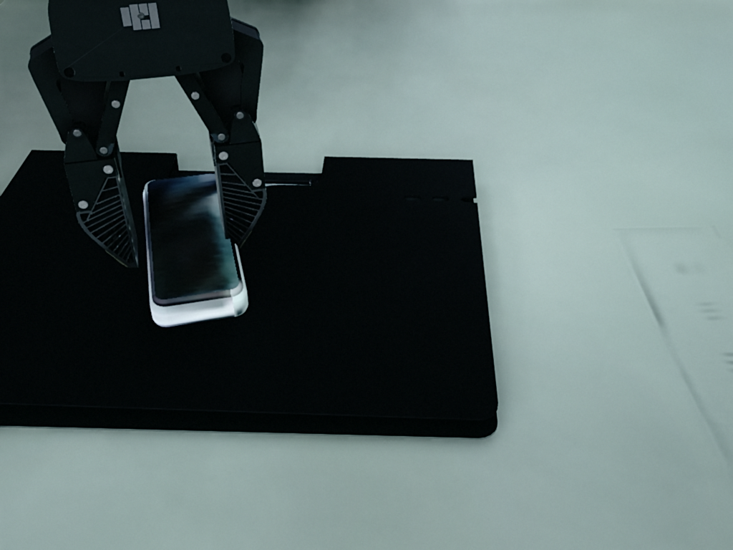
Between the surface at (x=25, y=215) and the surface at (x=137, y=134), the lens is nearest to the surface at (x=25, y=215).
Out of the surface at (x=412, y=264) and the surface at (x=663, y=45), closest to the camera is the surface at (x=412, y=264).
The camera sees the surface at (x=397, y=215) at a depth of 53 centimetres.
